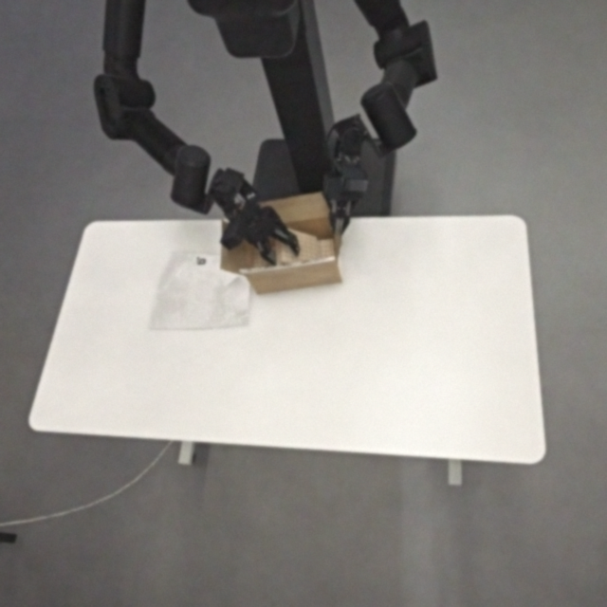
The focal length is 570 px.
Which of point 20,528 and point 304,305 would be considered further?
point 20,528

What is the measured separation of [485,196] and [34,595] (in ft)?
7.489

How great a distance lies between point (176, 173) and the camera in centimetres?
123.7

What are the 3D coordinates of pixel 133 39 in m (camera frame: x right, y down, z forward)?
(-0.382, -0.593, 1.272)

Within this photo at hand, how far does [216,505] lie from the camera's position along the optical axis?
2.013 metres

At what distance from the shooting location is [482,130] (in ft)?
8.269

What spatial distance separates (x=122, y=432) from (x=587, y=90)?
2.407 meters

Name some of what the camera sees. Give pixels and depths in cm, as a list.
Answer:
- clear plastic packaging [184,291]: 148.2 cm

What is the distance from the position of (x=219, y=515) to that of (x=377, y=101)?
4.924 feet

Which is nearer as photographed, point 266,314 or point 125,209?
point 266,314

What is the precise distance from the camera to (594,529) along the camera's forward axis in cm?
178.1

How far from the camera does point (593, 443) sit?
1.889 m

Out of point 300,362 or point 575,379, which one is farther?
point 575,379

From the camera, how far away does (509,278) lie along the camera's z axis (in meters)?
1.345

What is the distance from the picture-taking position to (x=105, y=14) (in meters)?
1.254

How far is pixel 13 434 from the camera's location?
2268mm

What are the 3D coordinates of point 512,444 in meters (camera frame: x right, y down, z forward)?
(0.440, 0.296, 1.190)

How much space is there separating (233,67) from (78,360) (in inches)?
81.10
